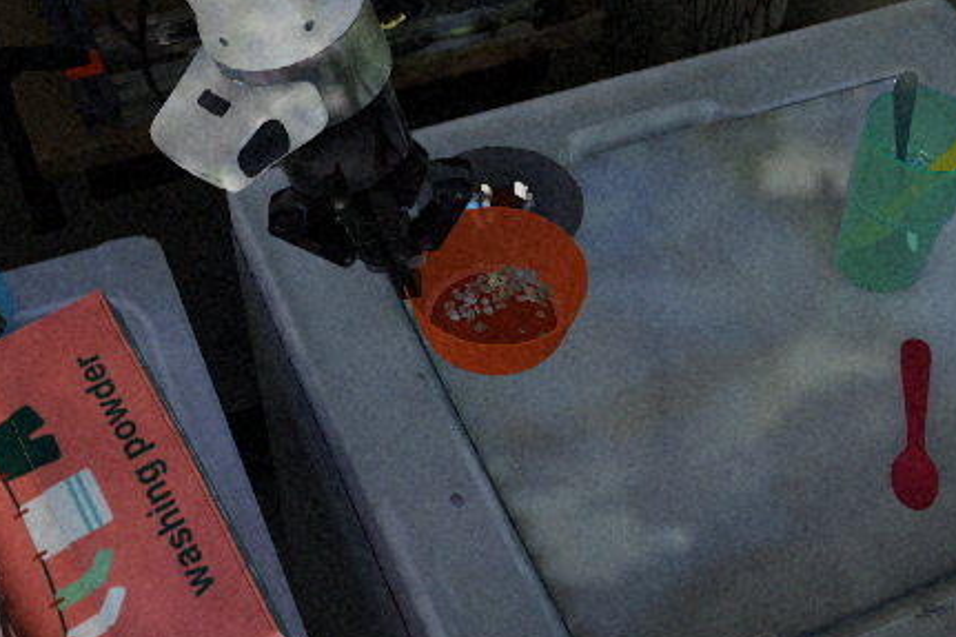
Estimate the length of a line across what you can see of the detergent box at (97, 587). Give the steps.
True size ≈ 11.1 cm
Edges: (6, 633), (232, 519)
Apparent size = √((232 − 6)² + (633 − 519)²) = 253 px
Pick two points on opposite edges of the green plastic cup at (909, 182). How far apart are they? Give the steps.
True size ≈ 15.5 cm
Edges: (878, 292), (936, 91)
Apparent size = √((936 − 878)² + (292 − 91)²) = 209 px
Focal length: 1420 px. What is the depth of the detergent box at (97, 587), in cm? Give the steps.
Distance from the camera = focal length × true size / apparent size = 1420 × 11.1 / 253 = 62.3 cm
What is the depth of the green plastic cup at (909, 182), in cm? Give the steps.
Distance from the camera = focal length × true size / apparent size = 1420 × 15.5 / 209 = 105.3 cm
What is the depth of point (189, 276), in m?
2.232
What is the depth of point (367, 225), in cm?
84.4
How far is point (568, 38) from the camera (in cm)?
155.0
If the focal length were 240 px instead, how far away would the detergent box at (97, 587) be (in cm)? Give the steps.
Distance from the camera = focal length × true size / apparent size = 240 × 11.1 / 253 = 10.5 cm
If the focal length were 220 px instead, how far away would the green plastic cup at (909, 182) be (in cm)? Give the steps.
Distance from the camera = focal length × true size / apparent size = 220 × 15.5 / 209 = 16.3 cm
